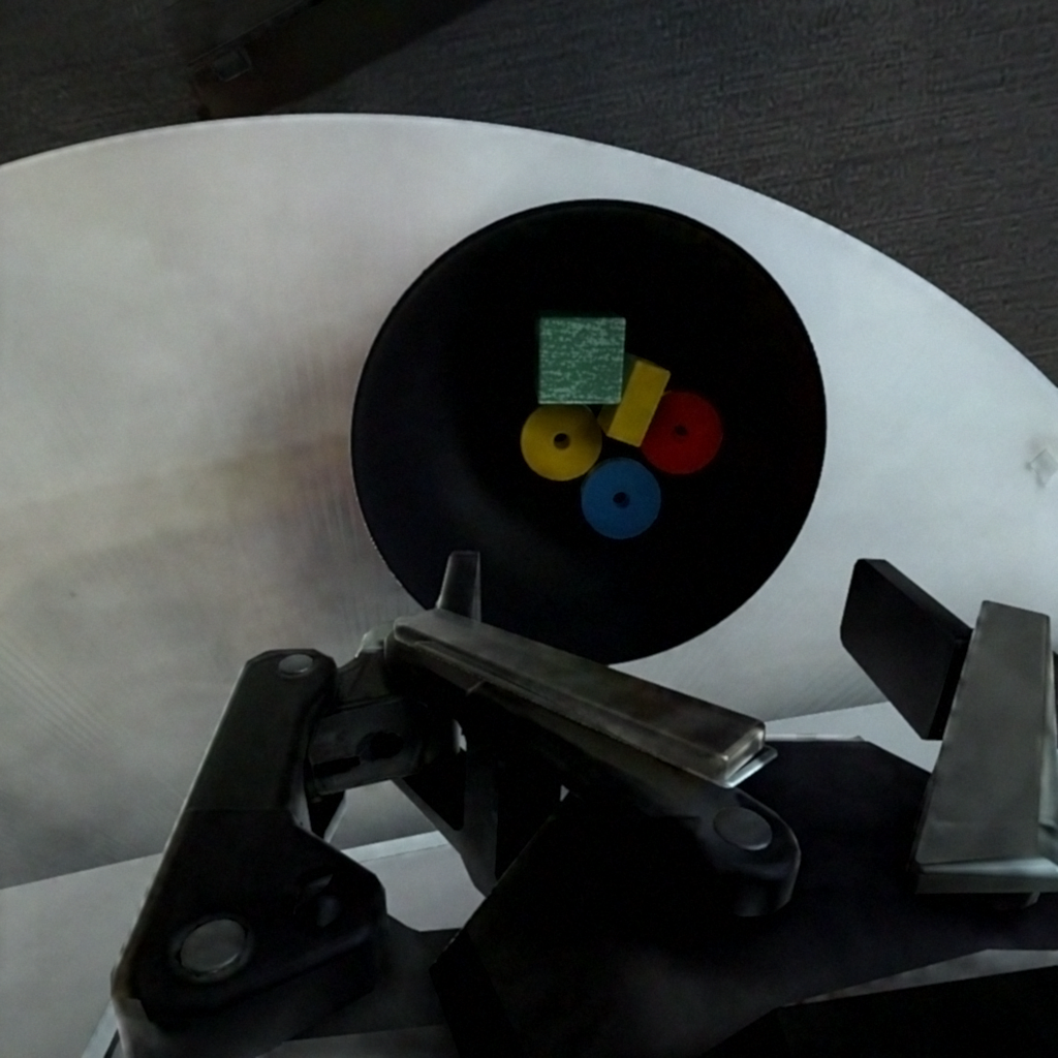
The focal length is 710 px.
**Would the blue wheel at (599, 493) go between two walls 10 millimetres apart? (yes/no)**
No

